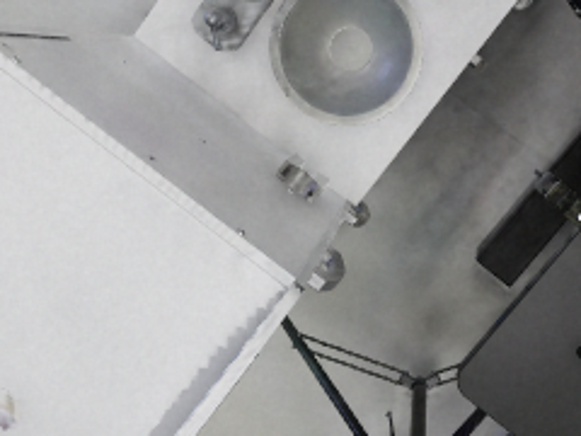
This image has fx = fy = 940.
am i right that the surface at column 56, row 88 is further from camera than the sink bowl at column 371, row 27 No
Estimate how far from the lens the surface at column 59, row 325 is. Around 68.2 centimetres
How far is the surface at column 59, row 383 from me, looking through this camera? Around 68.9 centimetres
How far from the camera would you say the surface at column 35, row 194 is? Around 66.9 centimetres
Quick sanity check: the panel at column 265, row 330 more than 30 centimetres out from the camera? Yes
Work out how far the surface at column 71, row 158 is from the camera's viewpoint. Around 66.1 centimetres
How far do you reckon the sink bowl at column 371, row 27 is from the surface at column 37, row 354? Around 54.3 centimetres
